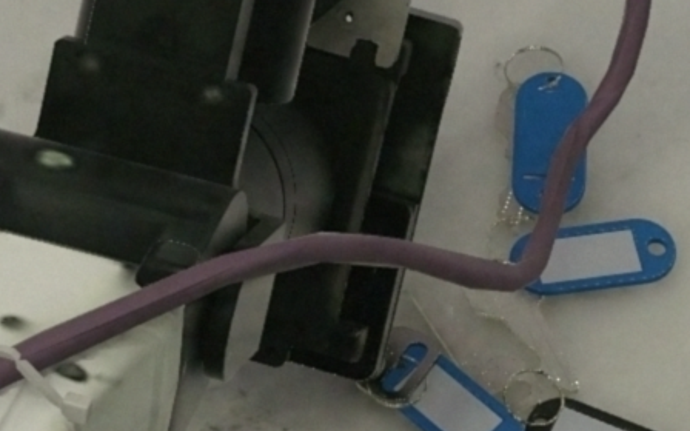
Is it the case that the spot at (136, 51) is closer to the camera than the spot at (490, 307)? Format: JSON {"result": true}
Which object has the greater depth, the spot at (345, 296) or the spot at (131, 394)? Format: JSON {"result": "spot at (345, 296)"}
How far apart are the spot at (197, 176) and the spot at (131, 394) in real space, point to point in feet? Format: JSON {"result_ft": 0.3}
The spot at (345, 296) is how far from the spot at (253, 320) in feet? Format: JSON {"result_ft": 0.5}
I need the actual distance from the spot at (490, 307) to the spot at (222, 133), not the on-screen one. [feet] Format: JSON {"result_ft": 0.9}
quick q: the spot at (222, 133) under 2 ft from the cam? Format: JSON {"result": false}
Depth to the spot at (253, 320), please. [feet] Format: JSON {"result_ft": 4.0}
